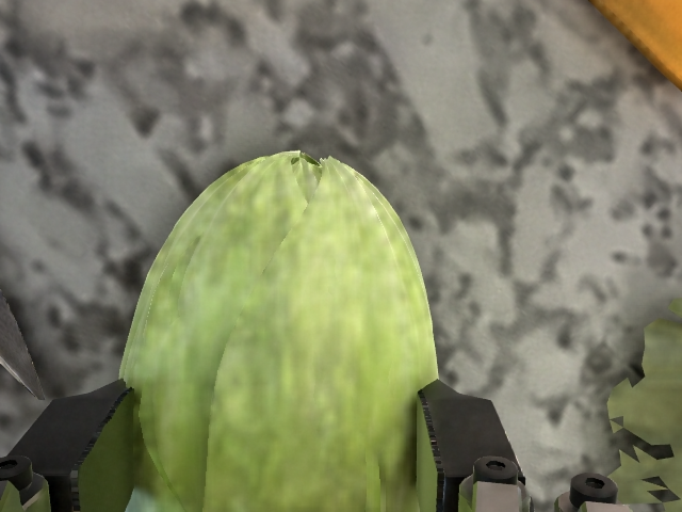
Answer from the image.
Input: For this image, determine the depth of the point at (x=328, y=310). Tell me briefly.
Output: Depth: 13.7 cm.
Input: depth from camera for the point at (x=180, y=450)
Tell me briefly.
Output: About 13.9 cm.
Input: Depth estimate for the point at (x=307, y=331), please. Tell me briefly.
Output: Maybe 13.5 cm.
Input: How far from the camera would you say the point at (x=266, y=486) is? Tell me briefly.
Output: Estimated at 13.4 cm.
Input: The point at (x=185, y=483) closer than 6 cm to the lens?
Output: No
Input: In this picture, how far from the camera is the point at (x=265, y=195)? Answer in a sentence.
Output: The point at (x=265, y=195) sits about 14.4 cm away.
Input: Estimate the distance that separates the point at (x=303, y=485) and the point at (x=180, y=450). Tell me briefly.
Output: Looks like 2.3 cm.
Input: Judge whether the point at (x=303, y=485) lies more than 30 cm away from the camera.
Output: No
